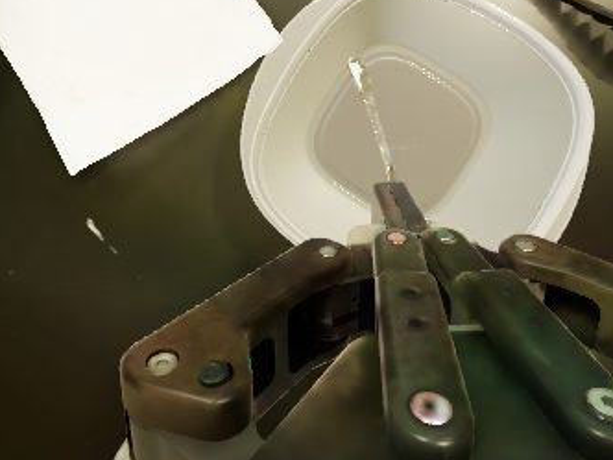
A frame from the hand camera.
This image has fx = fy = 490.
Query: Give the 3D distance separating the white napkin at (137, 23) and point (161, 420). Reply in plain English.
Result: Straight line: 30.6 cm.
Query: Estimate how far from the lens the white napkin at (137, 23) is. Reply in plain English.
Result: The depth is 31.9 cm.
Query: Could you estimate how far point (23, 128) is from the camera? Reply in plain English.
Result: I'd estimate 34.5 cm.
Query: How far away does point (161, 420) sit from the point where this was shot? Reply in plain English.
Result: 8.6 cm or so.
